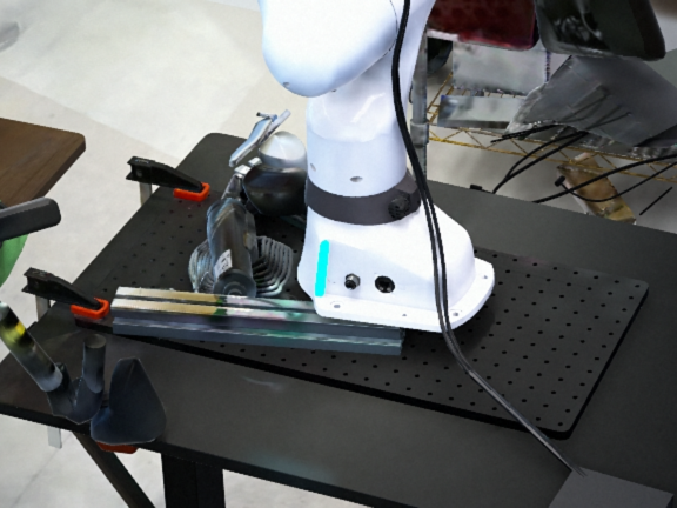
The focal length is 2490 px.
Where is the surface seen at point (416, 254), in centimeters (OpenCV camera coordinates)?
(8.6, 0.1, 274.2)

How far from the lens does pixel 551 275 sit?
2.92 m

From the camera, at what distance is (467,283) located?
2789 millimetres

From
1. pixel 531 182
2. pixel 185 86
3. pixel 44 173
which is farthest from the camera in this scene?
pixel 185 86

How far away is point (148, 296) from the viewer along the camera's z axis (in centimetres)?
283.5

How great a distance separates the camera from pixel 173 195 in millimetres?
3099

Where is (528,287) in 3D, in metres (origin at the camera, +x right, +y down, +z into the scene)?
(0.220, 0.039, 2.897)

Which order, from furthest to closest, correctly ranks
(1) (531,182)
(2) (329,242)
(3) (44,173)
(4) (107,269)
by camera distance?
(1) (531,182)
(3) (44,173)
(4) (107,269)
(2) (329,242)

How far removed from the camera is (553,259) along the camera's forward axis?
2963mm

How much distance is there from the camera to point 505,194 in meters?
4.39

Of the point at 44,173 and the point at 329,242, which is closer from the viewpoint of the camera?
the point at 329,242

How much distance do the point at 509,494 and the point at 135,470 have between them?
127.8cm

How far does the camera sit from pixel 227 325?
9.216ft

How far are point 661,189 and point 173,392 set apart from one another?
1817 millimetres

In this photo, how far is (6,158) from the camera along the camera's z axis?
3197mm

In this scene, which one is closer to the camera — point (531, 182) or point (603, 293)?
point (603, 293)

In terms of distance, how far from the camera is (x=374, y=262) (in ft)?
9.03

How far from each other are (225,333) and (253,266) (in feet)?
0.43

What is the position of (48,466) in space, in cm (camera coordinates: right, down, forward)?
(-44.2, 32.4, 379.8)

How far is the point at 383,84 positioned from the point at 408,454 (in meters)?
0.40

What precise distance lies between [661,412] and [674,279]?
25.4 cm

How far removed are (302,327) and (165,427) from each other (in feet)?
0.69

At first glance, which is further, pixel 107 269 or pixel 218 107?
pixel 218 107
